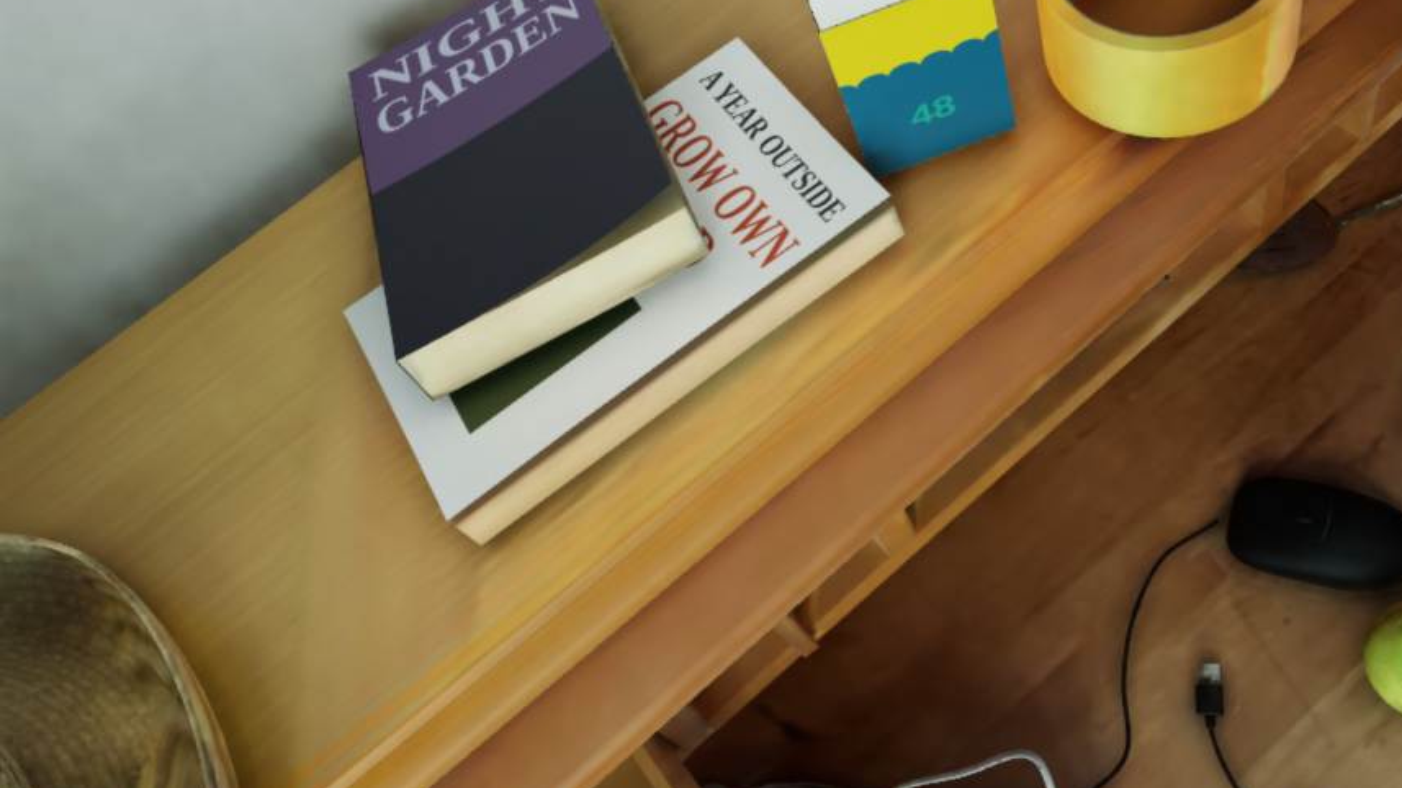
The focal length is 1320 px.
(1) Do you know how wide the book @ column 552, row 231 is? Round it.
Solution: ~4 inches.
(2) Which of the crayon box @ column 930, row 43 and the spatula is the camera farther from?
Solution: The spatula.
